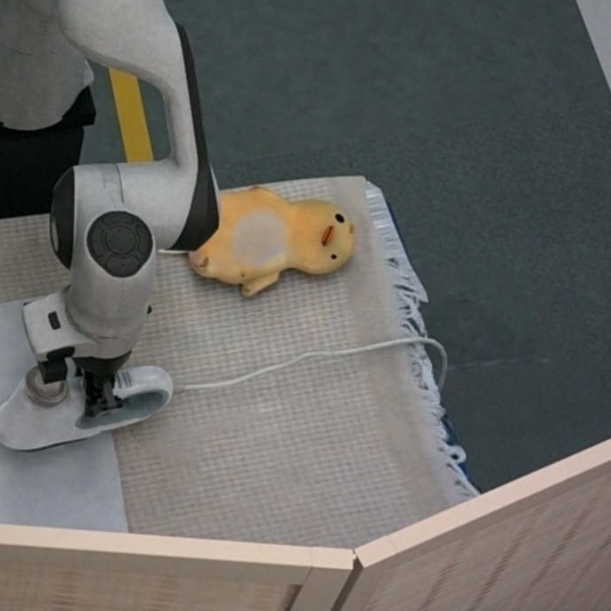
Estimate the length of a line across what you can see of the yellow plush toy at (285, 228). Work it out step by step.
Actual size ≈ 20.9 cm
Endpoints: (189, 258), (342, 211)
Apparent size = √((342 − 189)² + (258 − 211)²) = 160 px
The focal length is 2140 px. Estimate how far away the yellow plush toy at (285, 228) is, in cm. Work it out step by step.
Depth = focal length × actual size / apparent size = 2140 × 20.9 / 160 = 279.5 cm
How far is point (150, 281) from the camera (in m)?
2.234
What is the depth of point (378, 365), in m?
2.699
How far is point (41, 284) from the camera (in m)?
2.676
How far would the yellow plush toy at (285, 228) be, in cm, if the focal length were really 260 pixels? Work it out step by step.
Depth = focal length × actual size / apparent size = 260 × 20.9 / 160 = 34.0 cm
